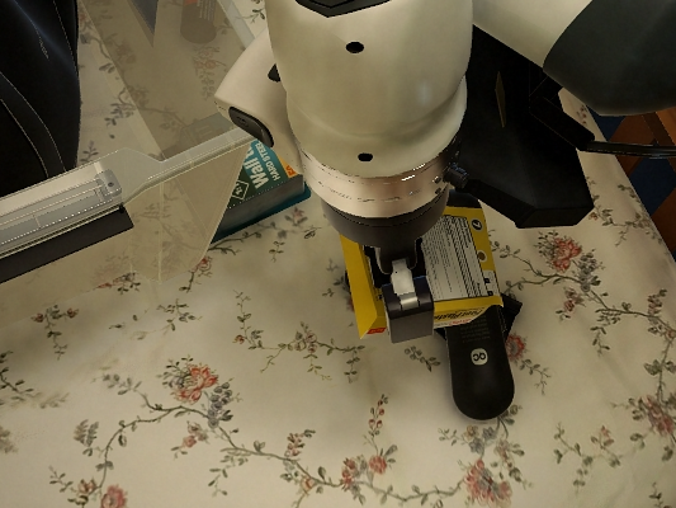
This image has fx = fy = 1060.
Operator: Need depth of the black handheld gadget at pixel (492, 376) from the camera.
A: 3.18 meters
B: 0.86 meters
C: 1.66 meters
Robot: B
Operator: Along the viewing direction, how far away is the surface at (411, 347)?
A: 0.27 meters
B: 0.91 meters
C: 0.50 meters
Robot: B
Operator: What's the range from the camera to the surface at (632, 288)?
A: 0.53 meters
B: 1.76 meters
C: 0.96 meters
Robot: C
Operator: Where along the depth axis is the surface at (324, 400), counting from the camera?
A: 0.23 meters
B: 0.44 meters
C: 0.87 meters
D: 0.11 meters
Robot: C
